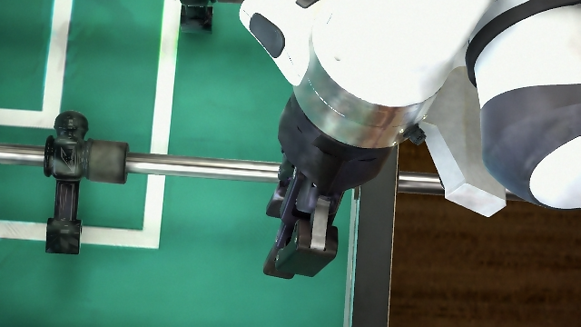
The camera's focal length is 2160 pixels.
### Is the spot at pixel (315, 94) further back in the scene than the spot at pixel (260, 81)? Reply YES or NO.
NO

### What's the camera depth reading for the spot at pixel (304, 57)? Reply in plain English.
The depth of the spot at pixel (304, 57) is 4.3 ft.

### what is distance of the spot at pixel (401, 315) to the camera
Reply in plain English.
The range from the camera to the spot at pixel (401, 315) is 7.9 ft.

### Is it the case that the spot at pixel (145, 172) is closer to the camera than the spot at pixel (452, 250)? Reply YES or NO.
YES

